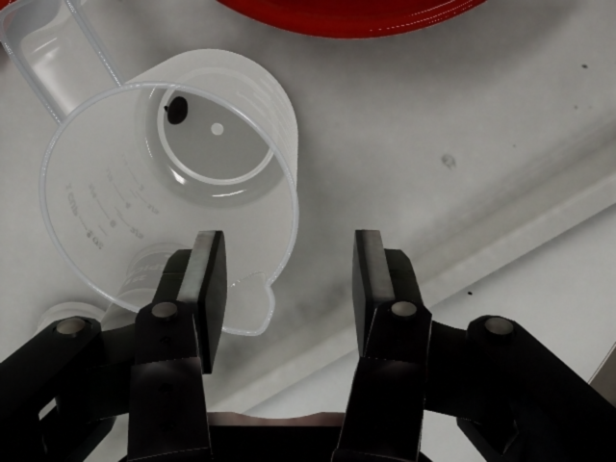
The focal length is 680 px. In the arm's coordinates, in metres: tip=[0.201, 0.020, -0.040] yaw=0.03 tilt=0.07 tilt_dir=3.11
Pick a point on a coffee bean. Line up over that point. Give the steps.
Coffee bean: pixel (175, 115)
Where the gripper would land: (296, 224)
Gap right in the picture ≈ -0.056 m
Gap up in the picture ≈ 0.010 m
Picture right, in the arm's axes = (cos(yaw), sin(yaw)) = (cos(0.03), sin(0.03)) = (1.000, 0.030)
Picture up, in the arm's axes = (-sin(yaw), cos(yaw)) = (-0.030, 1.000)
Move = gap right × picture right + gap up × picture up = -0.056 × (1.000, 0.030) + 0.010 × (-0.030, 1.000) = (-0.056, 0.008) m
Goal = tip + move = (0.201, 0.020) + (-0.056, 0.008) = (0.145, 0.028) m
Length of the move = √((-0.056)² + 0.008²) = 0.057 m
Lined up to begin with (within 0.02 m)? 0.057 ≥ 0.02, so no
